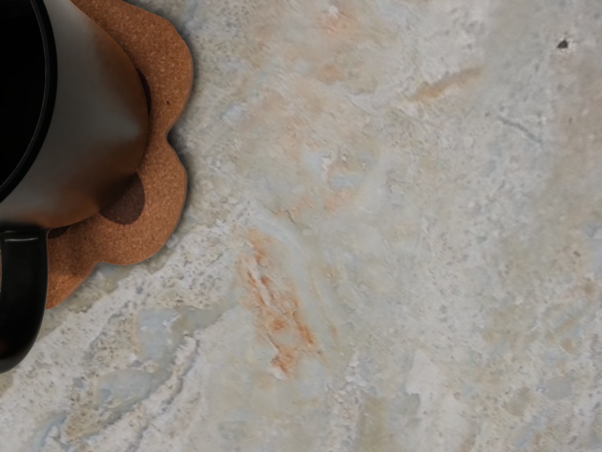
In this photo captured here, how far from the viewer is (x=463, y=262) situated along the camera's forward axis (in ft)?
0.85

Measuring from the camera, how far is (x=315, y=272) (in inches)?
10.25

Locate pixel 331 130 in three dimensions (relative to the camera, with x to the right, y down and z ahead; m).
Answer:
(0.012, -0.037, 0.259)

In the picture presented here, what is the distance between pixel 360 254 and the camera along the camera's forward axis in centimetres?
26.0

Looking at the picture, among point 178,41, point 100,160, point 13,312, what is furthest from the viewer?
point 178,41

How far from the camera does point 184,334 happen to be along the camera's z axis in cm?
26.1

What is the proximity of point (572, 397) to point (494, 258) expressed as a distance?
0.06 metres

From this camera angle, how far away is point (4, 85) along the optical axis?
0.799 feet

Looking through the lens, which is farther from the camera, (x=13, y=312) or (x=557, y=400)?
(x=557, y=400)

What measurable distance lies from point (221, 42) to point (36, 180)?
11.6cm

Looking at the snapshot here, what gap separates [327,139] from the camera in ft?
0.85

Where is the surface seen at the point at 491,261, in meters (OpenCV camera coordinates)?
(0.073, 0.014, 0.260)

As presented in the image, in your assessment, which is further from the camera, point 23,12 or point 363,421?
point 363,421

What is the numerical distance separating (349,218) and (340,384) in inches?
2.54

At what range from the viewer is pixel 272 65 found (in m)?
0.26

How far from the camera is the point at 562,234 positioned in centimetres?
26.0

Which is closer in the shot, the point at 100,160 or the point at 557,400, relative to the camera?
the point at 100,160

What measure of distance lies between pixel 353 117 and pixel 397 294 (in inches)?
2.76

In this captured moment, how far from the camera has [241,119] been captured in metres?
0.26

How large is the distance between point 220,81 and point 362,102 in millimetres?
55

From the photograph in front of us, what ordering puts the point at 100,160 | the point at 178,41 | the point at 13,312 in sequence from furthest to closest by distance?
the point at 178,41 → the point at 13,312 → the point at 100,160

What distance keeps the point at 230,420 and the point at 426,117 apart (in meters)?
0.14

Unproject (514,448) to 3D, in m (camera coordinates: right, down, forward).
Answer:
(0.083, 0.087, 0.262)
